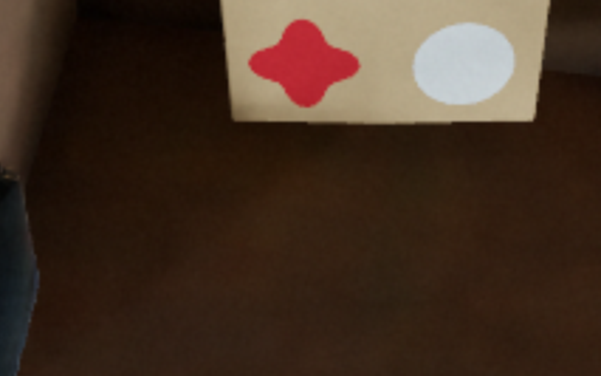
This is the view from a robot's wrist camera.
The point at column 560, row 255 lies at roughly 216 millimetres from the camera.
The point at column 173, row 269 has a depth from the camera of 204 millimetres.
The point at column 317, row 295 appears at a camera distance of 204 millimetres.
The distance between the lens and the point at column 167, row 57 is 242 millimetres.
